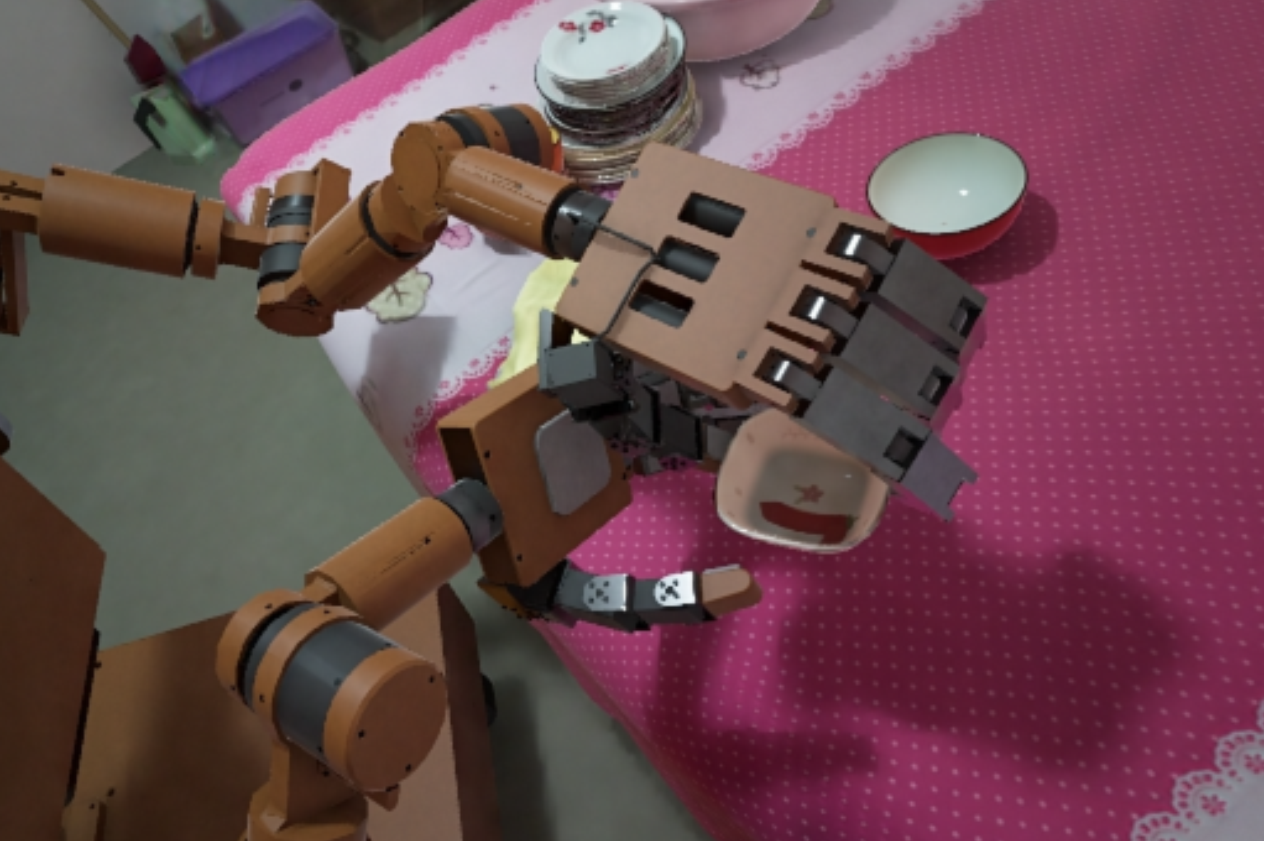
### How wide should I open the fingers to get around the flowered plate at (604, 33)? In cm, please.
13.7 centimetres

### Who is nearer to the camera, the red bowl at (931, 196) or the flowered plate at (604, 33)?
the red bowl

